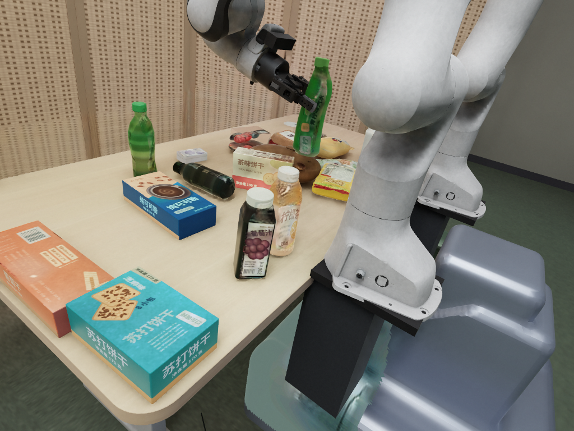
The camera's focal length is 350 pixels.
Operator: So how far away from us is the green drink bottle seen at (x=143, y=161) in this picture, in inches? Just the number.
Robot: 32.8
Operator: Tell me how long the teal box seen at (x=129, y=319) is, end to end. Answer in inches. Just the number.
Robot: 6.7
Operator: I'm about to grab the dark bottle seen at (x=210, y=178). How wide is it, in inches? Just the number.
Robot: 2.2
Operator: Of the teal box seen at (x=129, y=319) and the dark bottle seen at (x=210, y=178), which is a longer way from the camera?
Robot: dark bottle
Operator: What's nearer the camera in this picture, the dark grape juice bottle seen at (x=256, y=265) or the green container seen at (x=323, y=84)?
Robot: dark grape juice bottle
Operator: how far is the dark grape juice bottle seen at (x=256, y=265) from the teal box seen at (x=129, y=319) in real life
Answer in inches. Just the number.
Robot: 8.8
